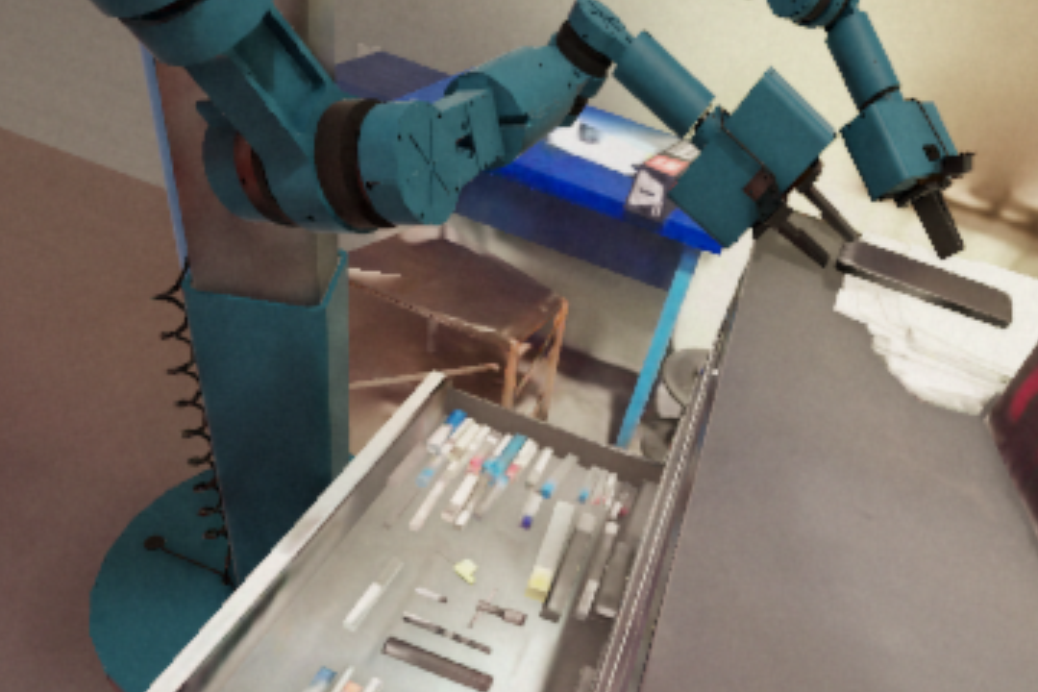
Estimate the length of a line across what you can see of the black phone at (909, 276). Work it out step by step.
Physical span ~ 17.1 cm
Edges: (839, 251), (1011, 313)
Span in pixels = sqrt((1011 - 839)**2 + (313 - 251)**2) = 183 px
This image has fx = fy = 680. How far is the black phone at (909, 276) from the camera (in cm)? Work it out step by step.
Distance from the camera = focal length * physical span / span in pixels = 680 * 17.1 / 183 = 63.5 cm
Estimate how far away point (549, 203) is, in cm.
167.3
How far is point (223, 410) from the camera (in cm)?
79.9
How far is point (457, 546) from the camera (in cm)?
88.0
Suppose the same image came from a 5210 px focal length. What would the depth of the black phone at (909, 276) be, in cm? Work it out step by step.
Distance from the camera = focal length * physical span / span in pixels = 5210 * 17.1 / 183 = 486.8 cm
